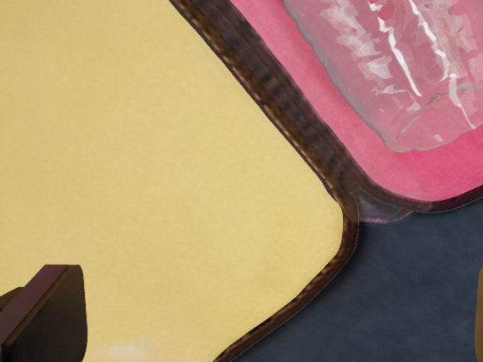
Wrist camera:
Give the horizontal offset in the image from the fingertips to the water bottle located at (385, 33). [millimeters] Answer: right by 35 millimeters
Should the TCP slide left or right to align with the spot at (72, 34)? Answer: left
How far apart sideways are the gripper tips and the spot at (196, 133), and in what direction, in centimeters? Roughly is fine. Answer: left by 4 centimeters
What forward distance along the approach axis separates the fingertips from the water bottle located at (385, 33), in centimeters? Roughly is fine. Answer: 10 centimeters
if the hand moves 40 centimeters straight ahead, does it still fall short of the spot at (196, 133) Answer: nope
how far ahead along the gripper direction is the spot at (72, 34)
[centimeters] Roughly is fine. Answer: 16 centimeters
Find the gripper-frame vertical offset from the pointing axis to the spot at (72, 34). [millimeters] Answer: up by 49 millimeters
